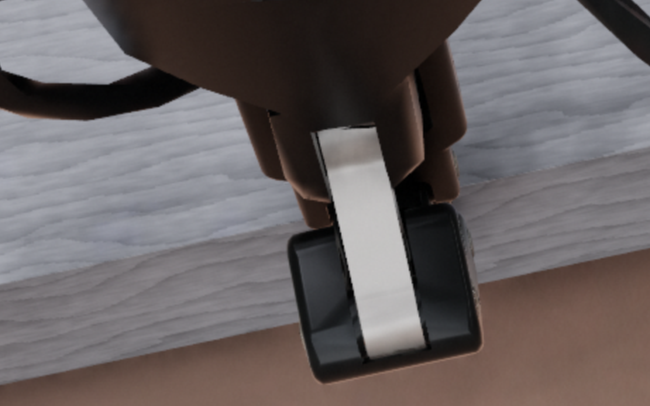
depth from camera for the surface at <615, 117>
Reply in plain English.
Its depth is about 0.691 metres.
Which sits in front relative to the camera, the surface at <207, 17> or the surface at <107, 50>? Reply in plain English.
The surface at <207, 17> is the nearer one.
I need the actual distance from the surface at <45, 165> to the surface at <270, 17>, not the on-screen one. Reply in plain English.
~0.194 metres
Pick the farther one: the surface at <499, 13> or the surface at <255, 65>. Reply in plain English.
The surface at <499, 13> lies farther out.
How far away from the viewer does the surface at <45, 165> sit? Reply in plain English.
Maybe 0.743 metres.
